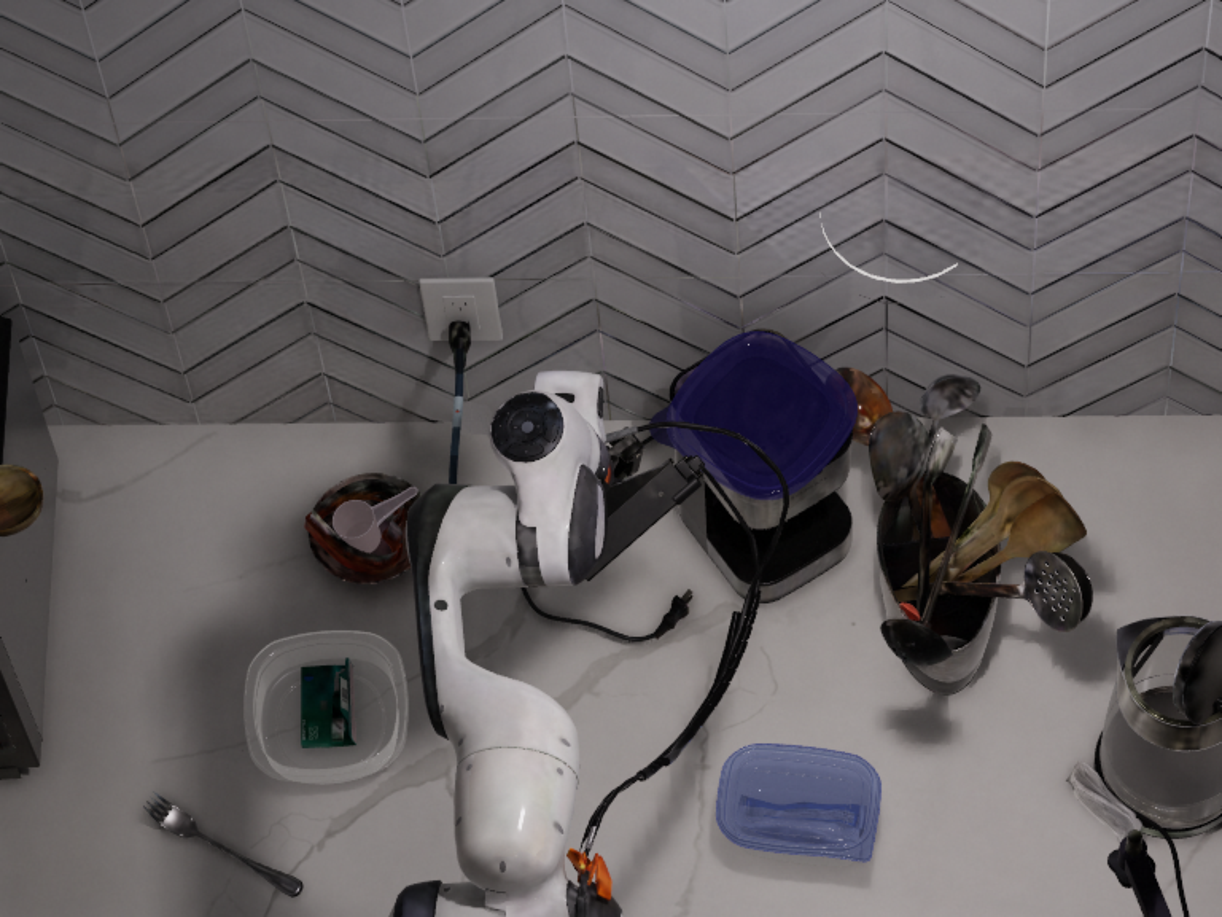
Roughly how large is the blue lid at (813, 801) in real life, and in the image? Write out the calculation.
Actual span: about 16.4 cm
Opposite edges: (717, 791), (879, 809)
Span in pixels = sqrt((879 - 717)^2 + (809 - 791)^2) = 163 px
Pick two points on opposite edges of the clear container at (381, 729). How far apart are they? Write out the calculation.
Actual span: about 17.2 cm
Opposite edges: (243, 707), (408, 707)
Span in pixels = 408 - 243 = 165 px
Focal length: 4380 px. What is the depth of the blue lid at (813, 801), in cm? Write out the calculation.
Distance = focal length * actual span / span in pixels = 4380 * 16.4 / 163 = 440.7 cm
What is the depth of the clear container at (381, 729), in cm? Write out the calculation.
Distance = focal length * actual span / span in pixels = 4380 * 17.2 / 165 = 456.6 cm
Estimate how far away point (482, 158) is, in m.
4.277
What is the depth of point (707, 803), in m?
4.506
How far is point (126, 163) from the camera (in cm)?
429.8
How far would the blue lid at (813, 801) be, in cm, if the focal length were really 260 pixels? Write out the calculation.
Distance = focal length * actual span / span in pixels = 260 * 16.4 / 163 = 26.2 cm
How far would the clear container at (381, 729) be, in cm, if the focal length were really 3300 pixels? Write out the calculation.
Distance = focal length * actual span / span in pixels = 3300 * 17.2 / 165 = 344.0 cm
